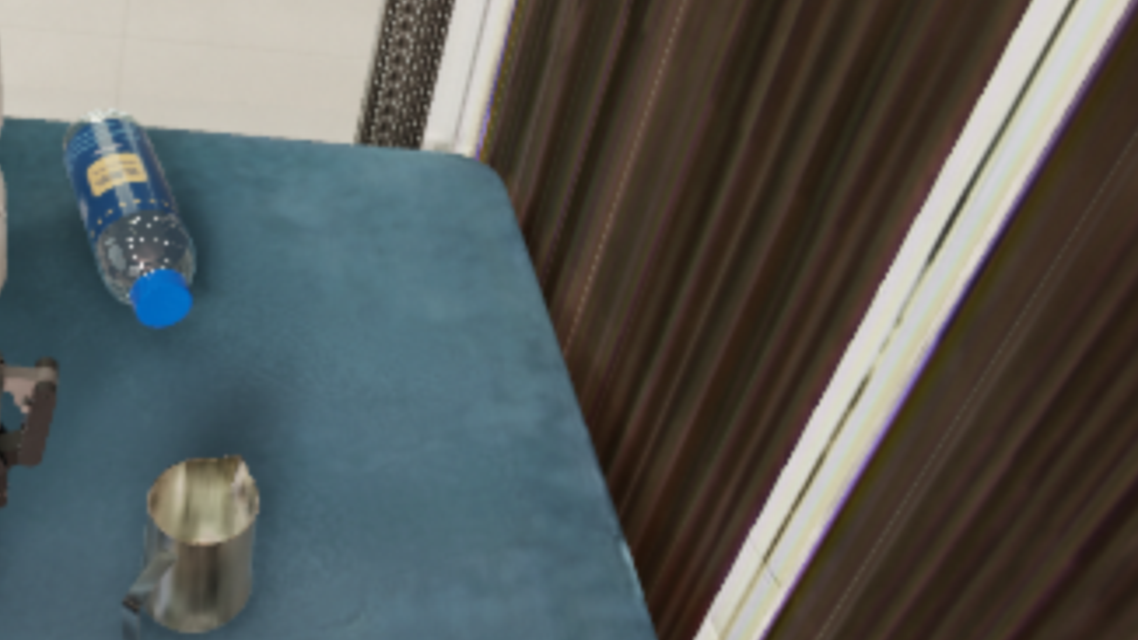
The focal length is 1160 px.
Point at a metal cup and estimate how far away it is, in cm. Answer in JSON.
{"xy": [190, 522], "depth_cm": 69.8}
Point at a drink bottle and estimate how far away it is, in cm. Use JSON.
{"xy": [124, 204], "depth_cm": 85.2}
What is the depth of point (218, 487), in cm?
67.9
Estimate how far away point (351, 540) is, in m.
0.735
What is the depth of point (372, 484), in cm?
77.5
